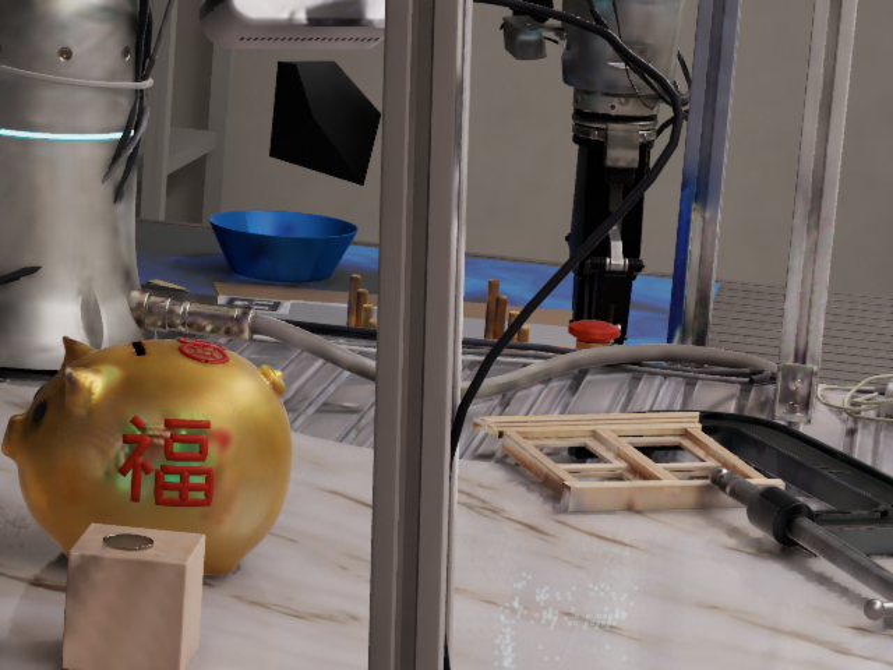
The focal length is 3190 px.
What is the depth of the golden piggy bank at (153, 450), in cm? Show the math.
Real span ≈ 15.7 cm
Edge pixels: (4, 432), (291, 468)
Span in pixels = √((291 - 4)² + (468 - 432)²) = 289 px
Depth = focal length × real span / span in pixels = 3190 × 15.7 / 289 = 173.3 cm
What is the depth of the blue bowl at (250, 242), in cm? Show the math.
Real span ≈ 12.6 cm
Edge pixels: (220, 246), (348, 246)
Span in pixels = 348 - 220 = 128 px
Depth = focal length × real span / span in pixels = 3190 × 12.6 / 128 = 314.0 cm
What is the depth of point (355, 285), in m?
2.65
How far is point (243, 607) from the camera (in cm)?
168.8
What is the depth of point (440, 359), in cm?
134.0
